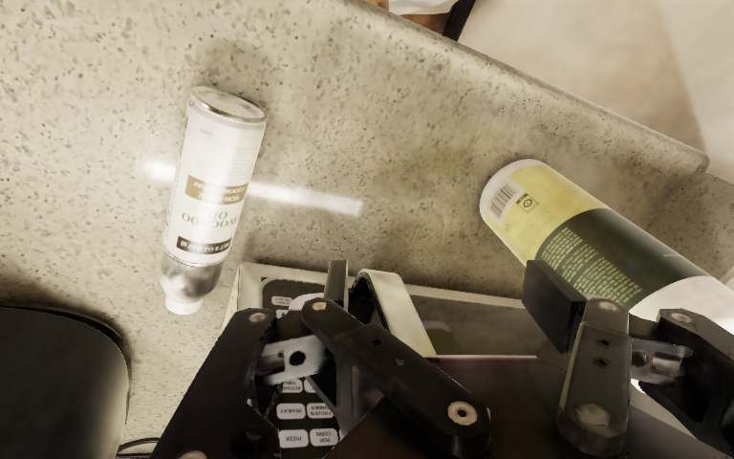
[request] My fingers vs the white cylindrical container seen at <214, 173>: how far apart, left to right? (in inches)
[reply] left: 5.3
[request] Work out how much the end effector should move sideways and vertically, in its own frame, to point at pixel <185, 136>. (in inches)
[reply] left: 6.0 / up: 2.1
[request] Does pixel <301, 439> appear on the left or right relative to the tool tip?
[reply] left
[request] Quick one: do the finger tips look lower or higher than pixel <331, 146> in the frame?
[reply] lower
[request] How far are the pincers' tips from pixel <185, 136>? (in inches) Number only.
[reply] 7.5
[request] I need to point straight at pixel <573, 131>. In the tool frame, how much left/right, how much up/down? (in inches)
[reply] right: 7.1 / up: 1.8
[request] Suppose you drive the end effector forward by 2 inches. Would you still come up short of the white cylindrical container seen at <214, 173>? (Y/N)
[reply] Y
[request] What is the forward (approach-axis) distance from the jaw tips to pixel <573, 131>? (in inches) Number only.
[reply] 8.9
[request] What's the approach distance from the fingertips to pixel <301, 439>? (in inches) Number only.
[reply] 0.3
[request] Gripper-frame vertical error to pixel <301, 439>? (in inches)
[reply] down: 4.4
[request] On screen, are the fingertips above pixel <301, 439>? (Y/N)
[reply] Y
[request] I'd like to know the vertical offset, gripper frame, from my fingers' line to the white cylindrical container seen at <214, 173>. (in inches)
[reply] up: 1.1
